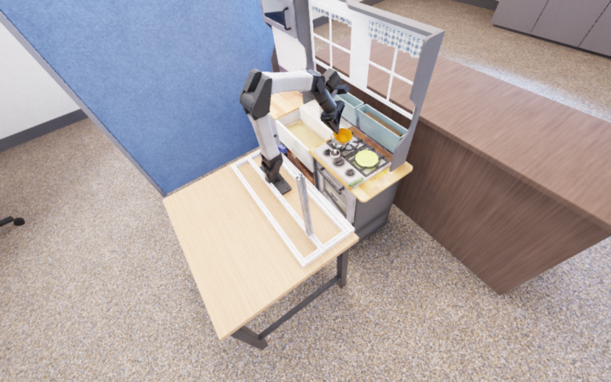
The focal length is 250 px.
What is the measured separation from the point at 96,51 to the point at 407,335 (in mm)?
1905

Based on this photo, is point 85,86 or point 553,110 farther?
point 85,86

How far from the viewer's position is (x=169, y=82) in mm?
1367

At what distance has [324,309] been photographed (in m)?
1.273

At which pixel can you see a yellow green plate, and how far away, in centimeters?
(361, 156), 110.6 centimeters

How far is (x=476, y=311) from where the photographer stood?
1.203 m

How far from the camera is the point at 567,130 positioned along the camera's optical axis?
932 millimetres

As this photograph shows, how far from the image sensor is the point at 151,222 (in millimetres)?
1703

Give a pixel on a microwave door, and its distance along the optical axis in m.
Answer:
[285, 17], 1.161 m

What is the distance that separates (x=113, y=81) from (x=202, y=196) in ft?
2.445

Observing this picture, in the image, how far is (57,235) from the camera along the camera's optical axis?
1.717 metres

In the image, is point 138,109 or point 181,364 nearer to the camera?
point 181,364

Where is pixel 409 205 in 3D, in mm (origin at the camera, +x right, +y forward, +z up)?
(603, 1468, -81)

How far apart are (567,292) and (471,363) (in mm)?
616

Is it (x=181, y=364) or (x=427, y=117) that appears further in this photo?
(x=181, y=364)

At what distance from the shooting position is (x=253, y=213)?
1.027 m

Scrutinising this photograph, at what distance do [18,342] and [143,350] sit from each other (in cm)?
70.7

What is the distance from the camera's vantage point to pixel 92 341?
50.84 inches

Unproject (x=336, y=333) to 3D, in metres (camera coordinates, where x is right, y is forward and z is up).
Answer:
(0.149, 1.205, -0.676)
